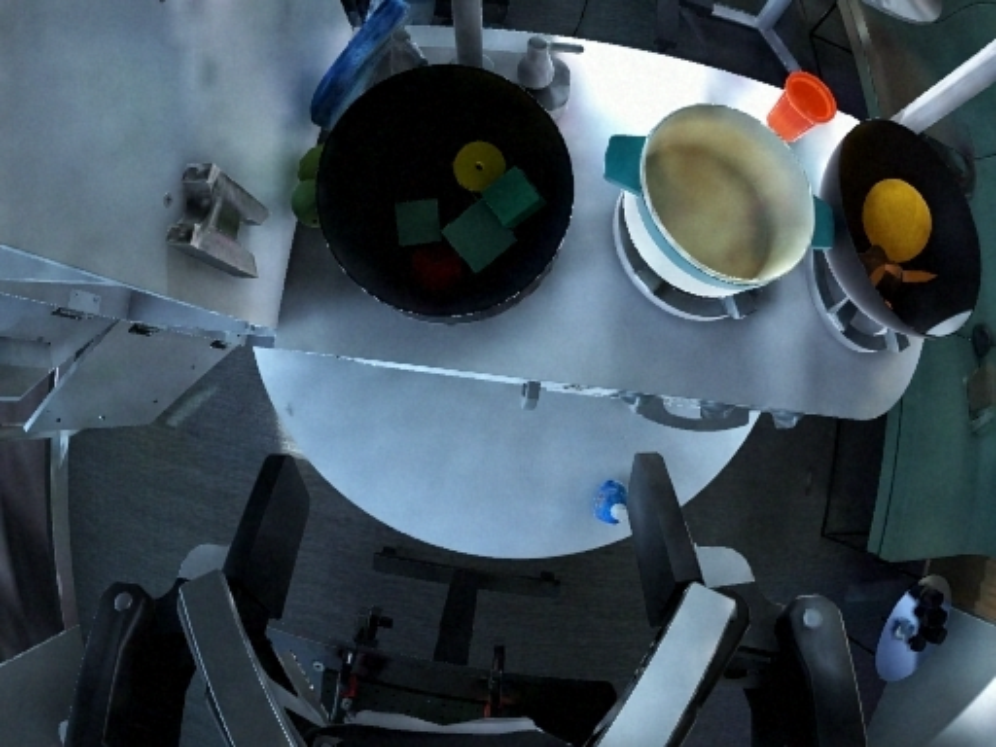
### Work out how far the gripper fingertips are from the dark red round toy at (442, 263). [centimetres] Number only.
24.2

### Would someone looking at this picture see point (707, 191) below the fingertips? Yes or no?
no

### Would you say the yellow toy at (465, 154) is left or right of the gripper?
left

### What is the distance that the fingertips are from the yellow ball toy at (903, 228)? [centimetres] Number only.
36.5

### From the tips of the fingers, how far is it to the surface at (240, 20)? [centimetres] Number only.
27.1

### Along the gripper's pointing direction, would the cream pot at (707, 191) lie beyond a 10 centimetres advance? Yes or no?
yes

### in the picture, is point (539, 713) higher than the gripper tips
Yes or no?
no

